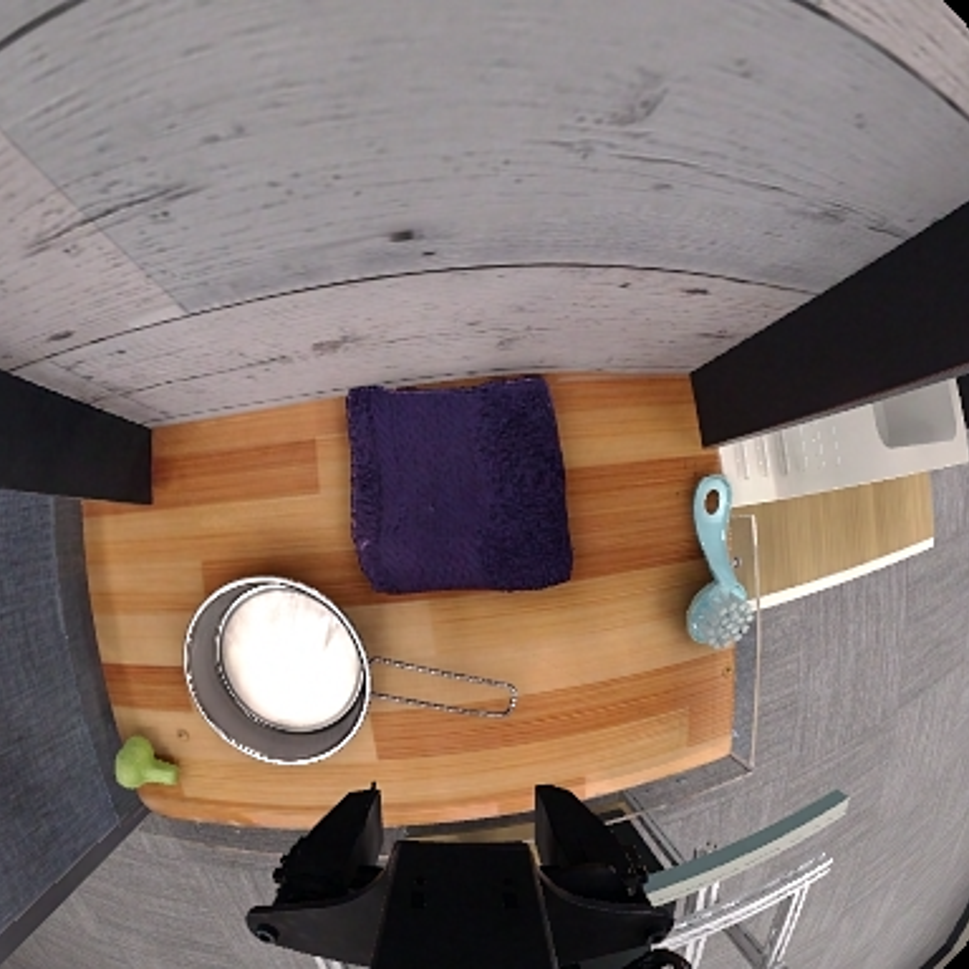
<question>Which of the dark purple folded cloth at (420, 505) and the green toy broccoli is closer to the fingertips?
A) the dark purple folded cloth
B) the green toy broccoli</question>
<answer>A)</answer>
<question>I need to center on the light blue brush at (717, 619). Shift left or right?
A) right
B) left</question>
<answer>A)</answer>
<question>Find: distance between gripper tips and the silver saucepan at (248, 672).
A) 94 millimetres
B) 150 millimetres</question>
<answer>B)</answer>
<question>Side of pixel (198, 763) with respect to the end effector: left or right?
A) right
B) left</question>
<answer>B)</answer>
<question>The gripper tips — how far from pixel (152, 669)?
A) 205 millimetres
B) 438 millimetres</question>
<answer>A)</answer>
<question>Am I, at my fingertips, closer than 71 millimetres to pixel (399, 616)?
A) Yes
B) No</question>
<answer>B)</answer>
<question>if the hand moves 100 millimetres straight ahead, does it still fall short of the light blue brush
A) No
B) Yes</question>
<answer>A)</answer>
